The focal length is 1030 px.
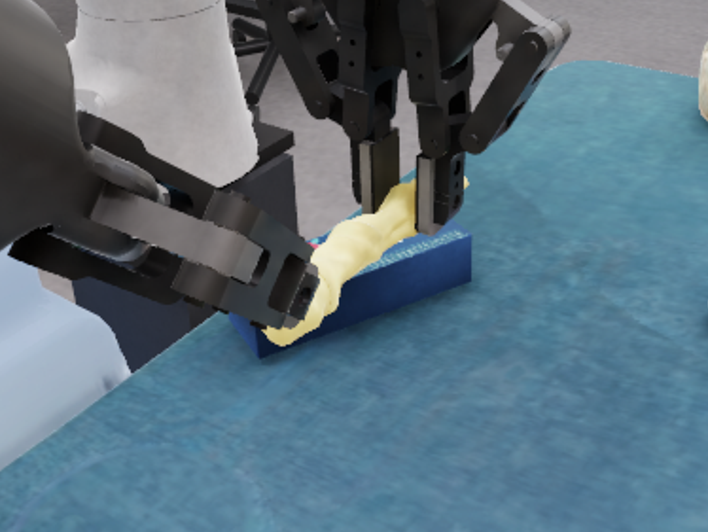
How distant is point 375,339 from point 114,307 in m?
0.320

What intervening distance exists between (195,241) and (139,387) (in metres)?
0.418

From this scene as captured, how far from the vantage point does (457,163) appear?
1.385 feet

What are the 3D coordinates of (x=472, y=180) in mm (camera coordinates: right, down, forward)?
(97, -70, 834)

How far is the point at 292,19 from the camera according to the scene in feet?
1.359

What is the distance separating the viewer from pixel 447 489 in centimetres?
55.1

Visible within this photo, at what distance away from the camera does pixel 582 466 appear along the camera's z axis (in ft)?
1.833

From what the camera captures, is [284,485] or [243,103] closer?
[284,485]

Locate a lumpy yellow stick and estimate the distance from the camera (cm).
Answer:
(334, 254), 40.0 cm

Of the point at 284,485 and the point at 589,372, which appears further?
the point at 589,372

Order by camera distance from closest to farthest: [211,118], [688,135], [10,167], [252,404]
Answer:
[10,167] < [252,404] < [211,118] < [688,135]

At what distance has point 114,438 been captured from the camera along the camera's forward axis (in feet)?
1.965

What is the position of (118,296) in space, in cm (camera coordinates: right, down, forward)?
(-19.6, 2.4, 88.7)

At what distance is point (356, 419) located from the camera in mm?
601

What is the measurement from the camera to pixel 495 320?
67.2 cm

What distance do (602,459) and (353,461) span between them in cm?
13.6

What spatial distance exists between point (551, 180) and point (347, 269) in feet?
1.523

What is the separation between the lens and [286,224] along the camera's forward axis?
912 millimetres
